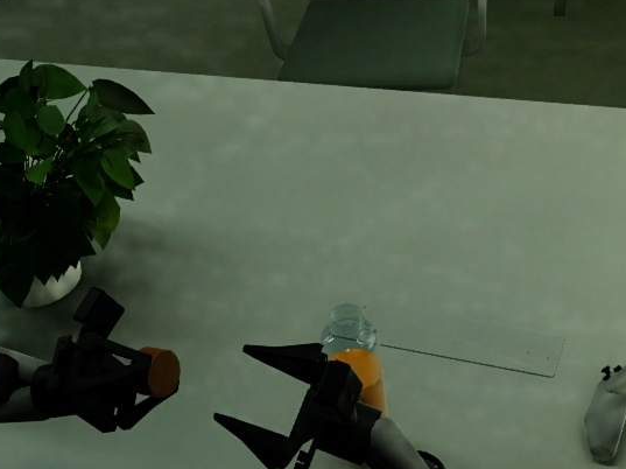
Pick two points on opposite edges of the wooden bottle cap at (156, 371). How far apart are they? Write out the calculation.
True size: about 4.8 cm
Edge pixels: (149, 396), (164, 348)
Size in pixels = sqrt((164 - 149)^2 + (396 - 348)^2) = 50 px
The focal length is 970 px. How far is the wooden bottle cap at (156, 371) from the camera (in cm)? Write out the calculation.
Depth = focal length * true size / size in pixels = 970 * 4.8 / 50 = 93.1 cm
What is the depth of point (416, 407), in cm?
119.3
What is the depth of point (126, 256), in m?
1.517
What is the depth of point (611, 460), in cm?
109.1
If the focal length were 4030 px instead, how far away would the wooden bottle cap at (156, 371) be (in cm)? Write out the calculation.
Depth = focal length * true size / size in pixels = 4030 * 4.8 / 50 = 386.9 cm
